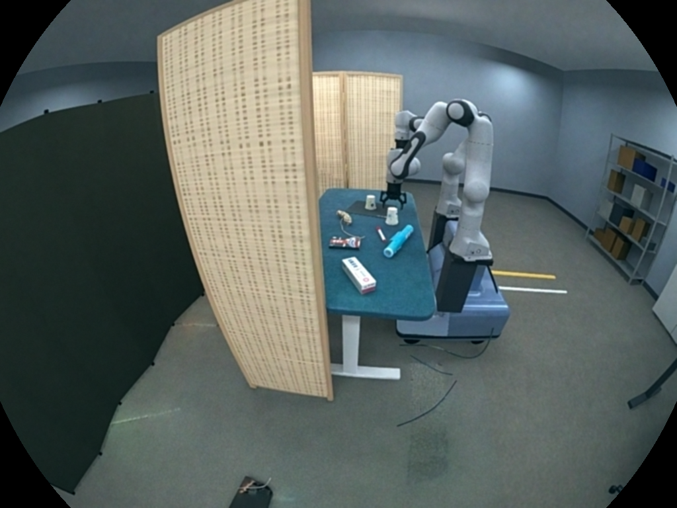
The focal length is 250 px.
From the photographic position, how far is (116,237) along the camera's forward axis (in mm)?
1120

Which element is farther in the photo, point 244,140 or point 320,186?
point 320,186

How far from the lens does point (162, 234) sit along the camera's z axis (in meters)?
1.524

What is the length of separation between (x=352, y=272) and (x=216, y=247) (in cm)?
51.6

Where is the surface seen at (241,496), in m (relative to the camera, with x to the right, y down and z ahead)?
(-0.448, 1.120, 0.731)

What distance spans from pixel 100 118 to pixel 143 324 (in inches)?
52.86

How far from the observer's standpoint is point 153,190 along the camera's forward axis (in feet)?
4.524

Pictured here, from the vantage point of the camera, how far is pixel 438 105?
89.6cm

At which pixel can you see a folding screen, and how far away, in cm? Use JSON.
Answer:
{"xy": [239, 82], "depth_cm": 50.9}

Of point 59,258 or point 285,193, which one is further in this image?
point 59,258

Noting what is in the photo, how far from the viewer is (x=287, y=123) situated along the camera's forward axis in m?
0.553

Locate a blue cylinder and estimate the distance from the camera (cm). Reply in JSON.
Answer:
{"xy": [398, 238], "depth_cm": 121.5}

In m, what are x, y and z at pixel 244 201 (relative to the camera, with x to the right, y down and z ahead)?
(-0.270, -0.152, 0.689)

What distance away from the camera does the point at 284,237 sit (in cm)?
72.9

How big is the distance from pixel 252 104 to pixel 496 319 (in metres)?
1.579

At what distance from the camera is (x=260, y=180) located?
64.7 centimetres

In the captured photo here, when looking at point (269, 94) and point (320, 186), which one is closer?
point (269, 94)

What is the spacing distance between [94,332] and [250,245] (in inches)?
47.80

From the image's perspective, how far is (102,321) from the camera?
975 mm
